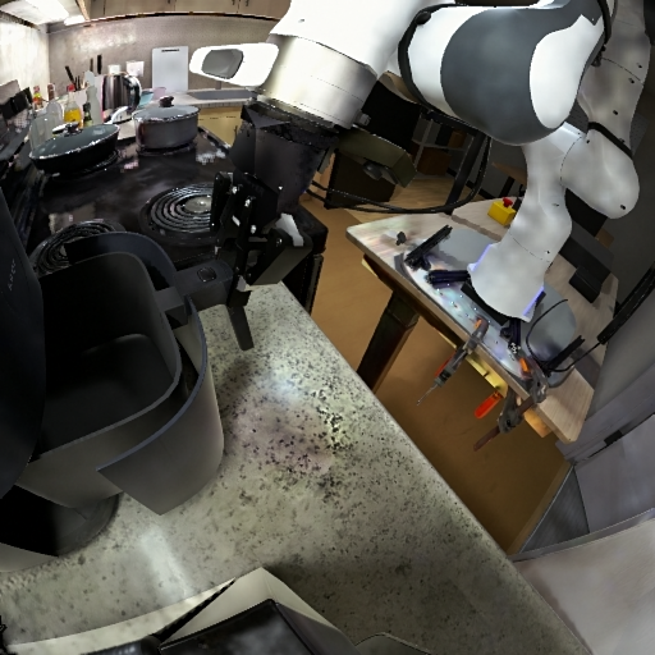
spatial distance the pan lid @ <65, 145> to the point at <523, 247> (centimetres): 102
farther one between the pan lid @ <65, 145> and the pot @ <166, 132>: pot
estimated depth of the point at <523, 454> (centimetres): 134
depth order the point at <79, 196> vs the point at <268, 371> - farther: point at <79, 196>
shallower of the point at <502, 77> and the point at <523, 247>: point at <502, 77>
